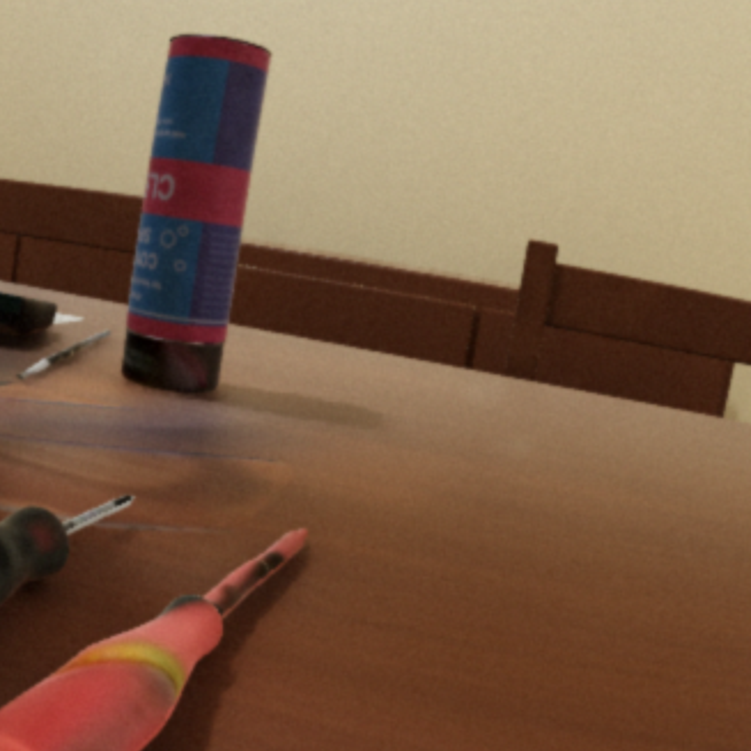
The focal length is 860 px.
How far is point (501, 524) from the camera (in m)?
0.298
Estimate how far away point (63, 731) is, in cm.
10.4
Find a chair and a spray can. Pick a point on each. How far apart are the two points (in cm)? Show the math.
Chair: pixel (17, 214), depth ≈ 103.8 cm
Spray can: pixel (203, 136), depth ≈ 40.5 cm
Difference across the image ≈ 35.7 cm
Depth difference = 103.8 − 40.5 = 63.3 cm
Distance = √(difference across the image² + depth difference²) = √(35.7² + 63.3²) = 72.7 cm
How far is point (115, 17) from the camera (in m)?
1.996
